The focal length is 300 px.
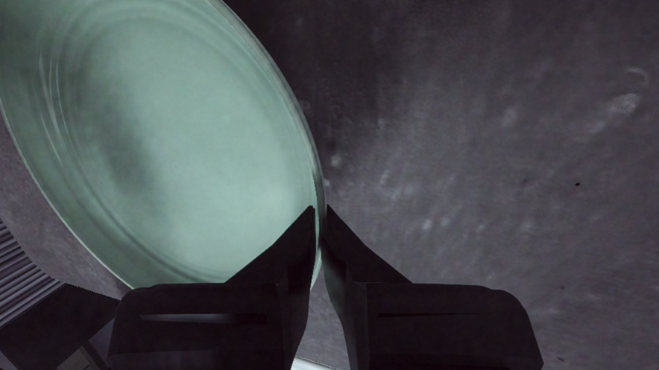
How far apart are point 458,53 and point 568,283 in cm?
16.7

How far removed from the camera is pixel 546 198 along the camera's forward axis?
0.599 feet

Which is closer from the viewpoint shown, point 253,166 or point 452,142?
point 253,166

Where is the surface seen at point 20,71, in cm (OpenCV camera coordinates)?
(-16.4, -6.0, 15.6)

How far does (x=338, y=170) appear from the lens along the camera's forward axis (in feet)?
0.729

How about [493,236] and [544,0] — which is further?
[493,236]

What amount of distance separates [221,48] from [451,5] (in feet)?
0.382

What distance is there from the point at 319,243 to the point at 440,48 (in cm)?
12.6

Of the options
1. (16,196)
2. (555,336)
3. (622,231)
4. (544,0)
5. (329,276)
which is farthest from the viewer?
(16,196)

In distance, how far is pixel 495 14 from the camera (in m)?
0.153

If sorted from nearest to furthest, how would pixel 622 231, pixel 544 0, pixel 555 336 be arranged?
pixel 544 0 → pixel 622 231 → pixel 555 336

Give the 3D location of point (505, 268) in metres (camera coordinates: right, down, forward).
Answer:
(0.123, 0.059, 0.212)

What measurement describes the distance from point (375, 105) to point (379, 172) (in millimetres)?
46

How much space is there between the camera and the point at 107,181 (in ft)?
0.642

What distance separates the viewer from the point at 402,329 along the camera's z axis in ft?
0.160

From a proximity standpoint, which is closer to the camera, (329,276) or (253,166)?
(329,276)

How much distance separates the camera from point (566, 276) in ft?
0.654

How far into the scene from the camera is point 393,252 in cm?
23.8

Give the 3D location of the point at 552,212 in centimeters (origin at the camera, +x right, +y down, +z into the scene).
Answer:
(13.5, 1.7, 18.5)

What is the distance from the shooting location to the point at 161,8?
0.416ft

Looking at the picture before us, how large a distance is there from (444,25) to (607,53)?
2.94 inches

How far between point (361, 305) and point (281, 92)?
70 mm

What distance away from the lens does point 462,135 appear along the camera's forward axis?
0.599ft
